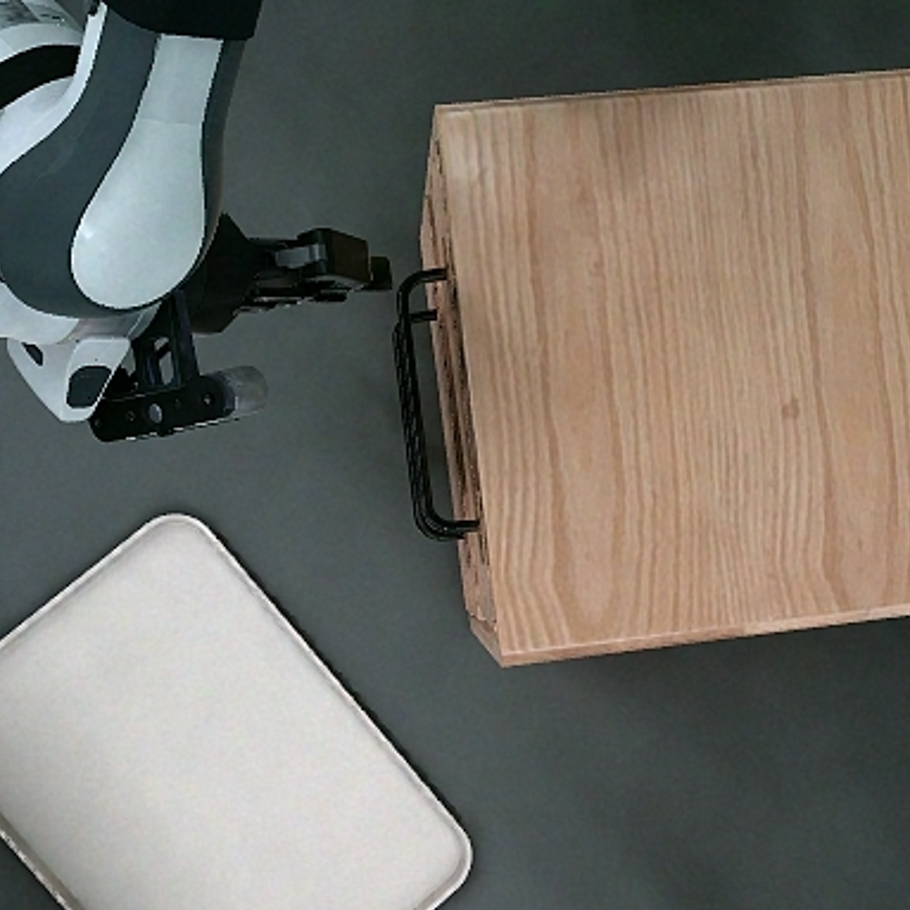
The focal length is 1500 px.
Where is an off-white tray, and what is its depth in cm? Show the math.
Position in the image: (262, 820)
Edge pixels: (61, 905), (334, 675)
Size in pixels = √((334 - 61)² + (905 - 675)²) = 357 px
Actual size ≈ 26.8 cm
Depth = focal length × actual size / size in pixels = 1500 × 26.8 / 357 = 112.6 cm
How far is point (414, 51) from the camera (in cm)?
122.8
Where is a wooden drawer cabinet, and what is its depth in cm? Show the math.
Position in the image: (749, 426)
Edge pixels: (674, 88), (743, 636)
Size in pixels = √((743 - 674)² + (636 - 88)²) = 552 px
Actual size ≈ 33.6 cm
Depth = focal length × actual size / size in pixels = 1500 × 33.6 / 552 = 91.3 cm
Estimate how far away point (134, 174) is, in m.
0.620
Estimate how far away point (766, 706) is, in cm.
125.8
